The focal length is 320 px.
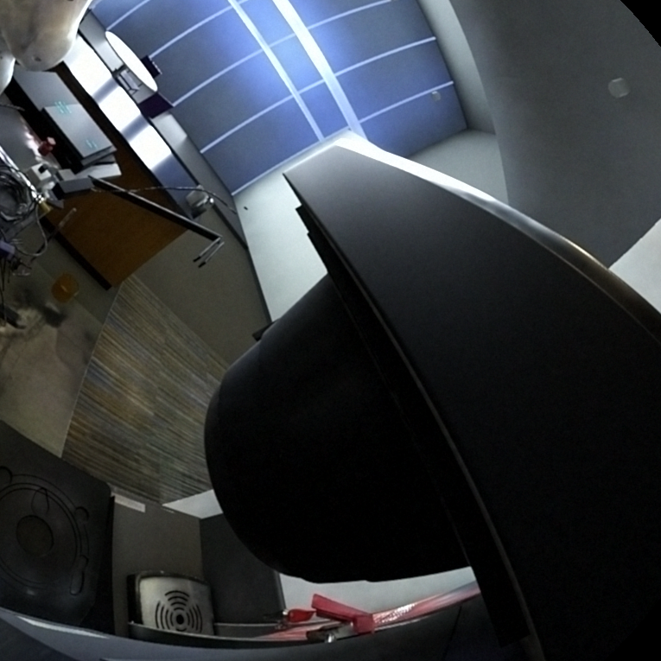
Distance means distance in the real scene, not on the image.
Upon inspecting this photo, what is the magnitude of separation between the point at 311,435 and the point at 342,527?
32 millimetres

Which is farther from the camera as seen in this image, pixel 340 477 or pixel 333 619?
pixel 333 619

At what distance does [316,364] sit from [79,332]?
1.814 m

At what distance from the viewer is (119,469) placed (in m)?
1.177

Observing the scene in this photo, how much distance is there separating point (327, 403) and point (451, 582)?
0.420 meters

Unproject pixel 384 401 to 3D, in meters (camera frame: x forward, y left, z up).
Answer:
(0.084, -0.015, -0.019)

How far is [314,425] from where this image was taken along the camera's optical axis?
9.2 cm

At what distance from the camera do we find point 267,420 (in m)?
0.103

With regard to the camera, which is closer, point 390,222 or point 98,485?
point 390,222

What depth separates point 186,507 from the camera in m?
0.550

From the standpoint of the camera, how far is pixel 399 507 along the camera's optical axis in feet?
0.260

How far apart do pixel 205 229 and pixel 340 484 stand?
0.945 metres

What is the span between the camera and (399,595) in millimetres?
326

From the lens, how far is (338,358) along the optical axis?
0.314 feet

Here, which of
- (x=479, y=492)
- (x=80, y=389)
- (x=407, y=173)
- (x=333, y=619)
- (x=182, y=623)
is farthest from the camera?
(x=80, y=389)

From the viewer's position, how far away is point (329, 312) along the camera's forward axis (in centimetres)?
10.8

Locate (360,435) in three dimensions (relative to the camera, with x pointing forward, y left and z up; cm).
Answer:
(8.5, -0.9, -2.9)

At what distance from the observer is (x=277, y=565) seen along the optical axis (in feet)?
0.338

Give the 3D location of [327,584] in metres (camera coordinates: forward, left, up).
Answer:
(0.371, -0.010, -0.379)

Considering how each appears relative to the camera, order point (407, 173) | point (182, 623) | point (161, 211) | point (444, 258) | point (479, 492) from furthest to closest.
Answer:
point (161, 211)
point (182, 623)
point (407, 173)
point (444, 258)
point (479, 492)

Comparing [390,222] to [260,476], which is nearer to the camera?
[390,222]

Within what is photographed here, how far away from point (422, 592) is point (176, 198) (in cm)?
184.0

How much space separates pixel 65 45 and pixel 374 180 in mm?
559
